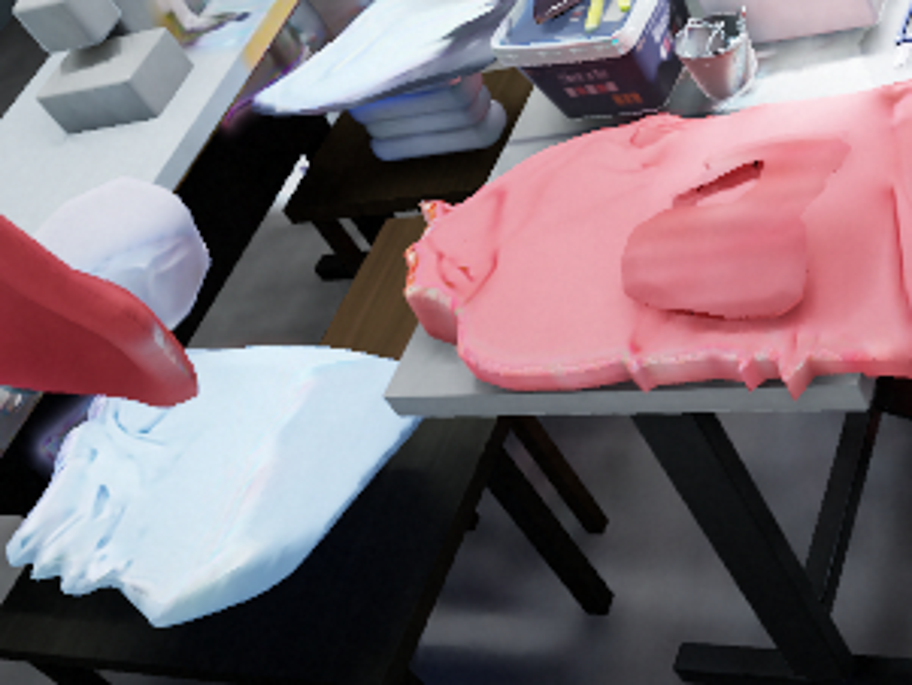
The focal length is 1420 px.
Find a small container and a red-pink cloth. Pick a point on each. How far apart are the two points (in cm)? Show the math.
Small container: pixel (719, 71), depth ≈ 161.4 cm
Red-pink cloth: pixel (677, 271), depth ≈ 140.8 cm
Offset in the image plane ≈ 25.7 cm
Depth offset = 161.4 - 140.8 = 20.6 cm
Straight-line distance = √(offset in the image plane² + depth offset²) = √(25.7² + 20.6²) = 32.9 cm
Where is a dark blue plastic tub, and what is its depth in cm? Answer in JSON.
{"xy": [622, 80], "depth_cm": 165.0}
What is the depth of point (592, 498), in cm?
229.6
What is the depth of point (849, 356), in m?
1.28
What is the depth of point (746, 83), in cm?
164.1
